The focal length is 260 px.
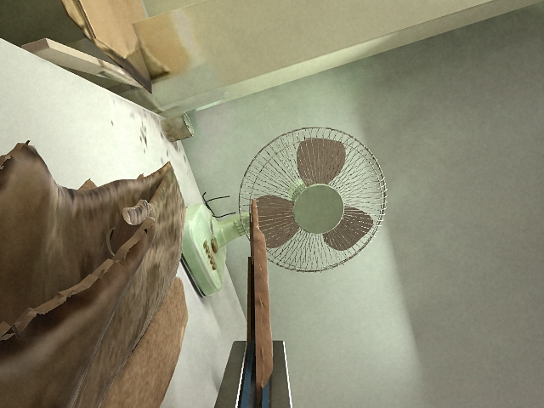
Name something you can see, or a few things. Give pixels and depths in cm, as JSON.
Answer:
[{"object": "brown angular panel", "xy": [262, 299], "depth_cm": 10.6}, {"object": "grey-brown cylinder", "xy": [176, 123], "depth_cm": 83.7}, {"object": "light green desk fan", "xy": [314, 200], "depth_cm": 68.1}]

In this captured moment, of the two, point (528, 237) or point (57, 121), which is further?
point (528, 237)

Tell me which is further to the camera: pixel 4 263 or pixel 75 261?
pixel 75 261

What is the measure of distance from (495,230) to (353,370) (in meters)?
0.914

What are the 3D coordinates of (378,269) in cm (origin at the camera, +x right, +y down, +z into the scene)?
(47.9, 29.2, 115.9)

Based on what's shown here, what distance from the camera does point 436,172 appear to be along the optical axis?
110.2 centimetres

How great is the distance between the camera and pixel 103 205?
7.86 inches

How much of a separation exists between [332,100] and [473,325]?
48.60 inches

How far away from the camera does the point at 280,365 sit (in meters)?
0.091

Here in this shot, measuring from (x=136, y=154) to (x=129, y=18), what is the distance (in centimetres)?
49.8

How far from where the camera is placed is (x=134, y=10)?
86.7 centimetres

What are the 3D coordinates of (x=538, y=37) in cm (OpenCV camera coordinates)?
(107.1, -66.8, 103.7)

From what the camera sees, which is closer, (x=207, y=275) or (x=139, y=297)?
(x=139, y=297)

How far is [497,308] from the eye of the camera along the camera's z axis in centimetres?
121.9

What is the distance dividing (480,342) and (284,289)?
0.996 metres

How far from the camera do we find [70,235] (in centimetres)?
14.8

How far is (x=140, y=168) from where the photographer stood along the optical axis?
0.609 m

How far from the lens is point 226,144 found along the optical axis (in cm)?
104.2
